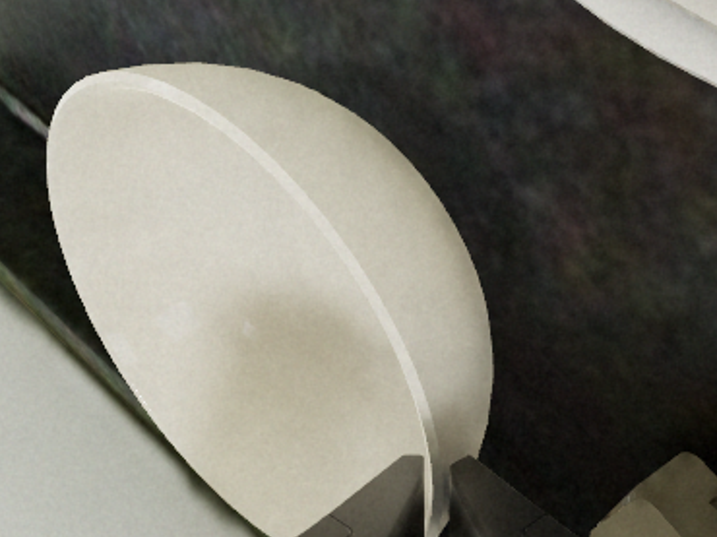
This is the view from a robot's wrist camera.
What's the length of the vector from the off-white utensil at column 295, row 280 to the surface at column 402, row 140?
(1) 0.082 m
(2) 0.047 m
Answer: (2) 0.047 m
What's the length of the vector from the surface at column 504, row 33 to the surface at column 623, row 142?
(1) 0.012 m
(2) 0.063 m
(3) 0.036 m
(4) 0.020 m
Answer: (3) 0.036 m
What's the length of the vector from the surface at column 43, row 33 to the surface at column 659, row 278?
(1) 0.977 m
(2) 0.260 m
(3) 0.504 m
(4) 0.134 m
Answer: (2) 0.260 m
What's the length of the vector from the surface at column 305, row 417 to the surface at column 361, row 204?
(1) 0.050 m
(2) 0.101 m
(3) 0.025 m
(4) 0.012 m
Answer: (2) 0.101 m
Judging by depth only, is the surface at column 504, row 33 nearer to the viewer than the surface at column 305, row 417?
(1) Yes
(2) No
Answer: (1) Yes
The surface at column 659, row 278 — depth?
(1) 0.186 m
(2) 0.907 m
(3) 0.535 m
(4) 0.316 m
Answer: (1) 0.186 m
